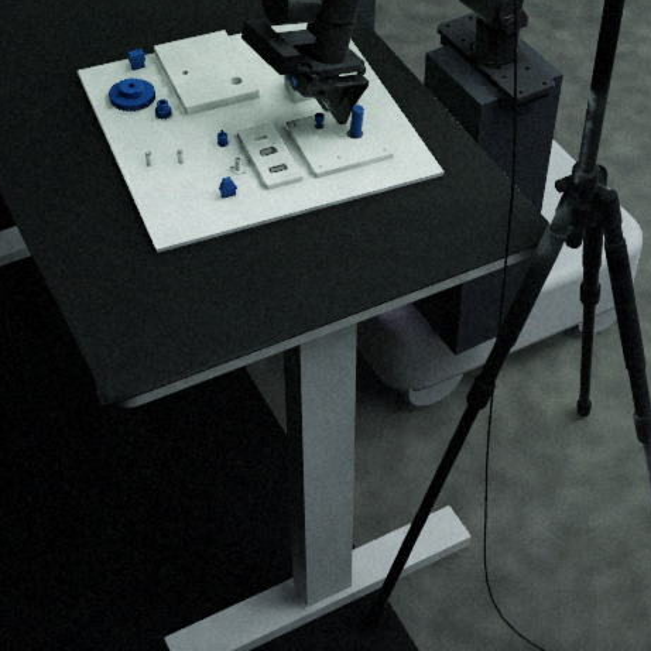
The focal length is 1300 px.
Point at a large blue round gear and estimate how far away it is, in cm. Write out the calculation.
Location: (137, 89)
Edge pixels: (109, 94), (154, 94)
Apparent size = 154 − 109 = 45 px
Physical size ≈ 6.2 cm
Distance from the camera = focal length × physical size ÷ apparent size = 1300 × 6.2 ÷ 45 = 179.1 cm
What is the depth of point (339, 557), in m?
1.991
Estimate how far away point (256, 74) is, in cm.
180.5
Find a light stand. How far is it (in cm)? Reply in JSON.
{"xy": [581, 188], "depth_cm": 151.0}
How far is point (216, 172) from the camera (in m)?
1.661
